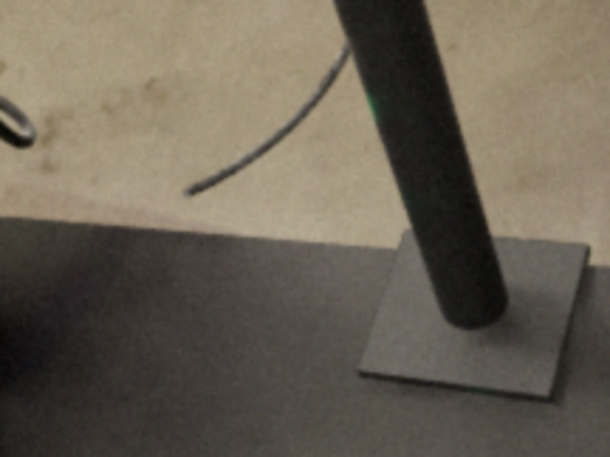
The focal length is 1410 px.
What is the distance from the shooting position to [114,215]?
188.1 centimetres

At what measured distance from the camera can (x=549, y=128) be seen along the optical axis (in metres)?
1.768

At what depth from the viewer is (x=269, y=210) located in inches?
71.30

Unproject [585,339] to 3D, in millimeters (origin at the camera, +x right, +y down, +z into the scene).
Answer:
(111, 45, 583)

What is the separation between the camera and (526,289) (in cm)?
59.7

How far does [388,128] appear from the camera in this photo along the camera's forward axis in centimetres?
50.1

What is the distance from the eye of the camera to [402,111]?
0.491 m

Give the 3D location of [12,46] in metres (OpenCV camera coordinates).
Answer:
(-0.453, -0.284, 2.167)

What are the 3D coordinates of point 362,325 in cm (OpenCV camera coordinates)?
(2.4, 4.2, 61.6)

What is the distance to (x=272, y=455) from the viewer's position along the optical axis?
0.587 m

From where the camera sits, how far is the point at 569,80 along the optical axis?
180.7cm

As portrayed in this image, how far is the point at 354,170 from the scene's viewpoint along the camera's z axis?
5.947ft

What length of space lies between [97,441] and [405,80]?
232 mm
